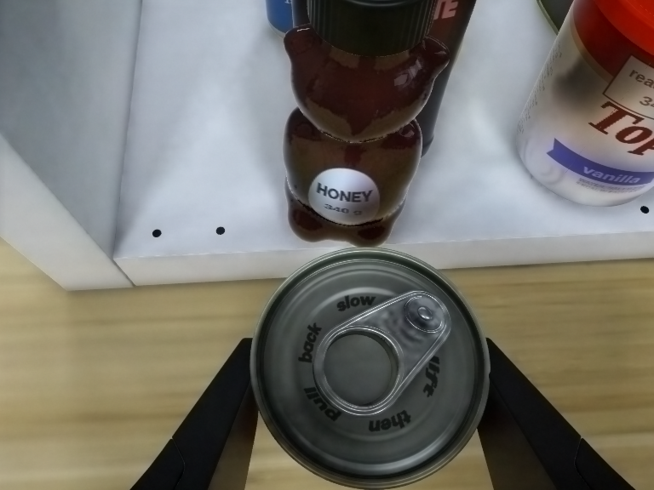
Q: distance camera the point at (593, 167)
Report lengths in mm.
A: 250
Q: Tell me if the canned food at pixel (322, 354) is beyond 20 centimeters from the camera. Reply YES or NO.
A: NO
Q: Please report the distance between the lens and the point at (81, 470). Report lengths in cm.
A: 26
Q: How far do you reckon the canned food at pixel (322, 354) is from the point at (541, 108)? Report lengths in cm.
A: 20
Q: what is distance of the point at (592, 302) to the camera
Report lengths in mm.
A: 298
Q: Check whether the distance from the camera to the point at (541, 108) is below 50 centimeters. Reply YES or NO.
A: YES
